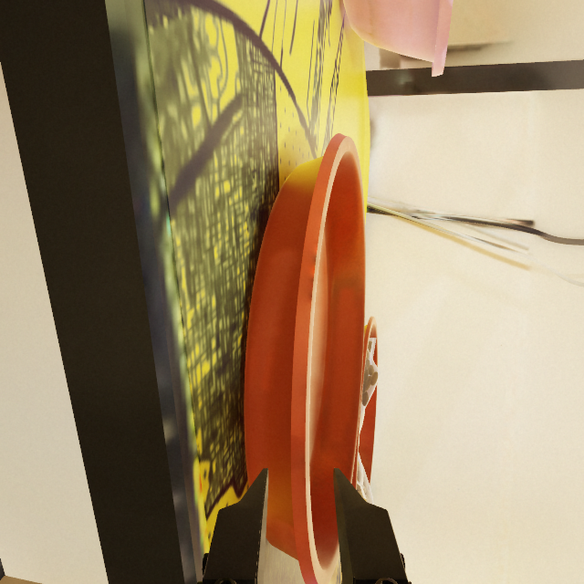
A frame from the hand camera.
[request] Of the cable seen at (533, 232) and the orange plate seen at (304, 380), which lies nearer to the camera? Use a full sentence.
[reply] In the comparison between the cable seen at (533, 232) and the orange plate seen at (304, 380), the closer to the camera is the orange plate.
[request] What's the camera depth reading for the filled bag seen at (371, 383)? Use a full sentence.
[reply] From the look of it, the filled bag seen at (371, 383) is 465 mm from the camera.
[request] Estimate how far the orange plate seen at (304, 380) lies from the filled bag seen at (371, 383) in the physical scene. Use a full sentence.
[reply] The vector from the filled bag seen at (371, 383) to the orange plate seen at (304, 380) has a length of 301 mm.
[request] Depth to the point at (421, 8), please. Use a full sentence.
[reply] The distance between the camera and the point at (421, 8) comes out to 355 mm.
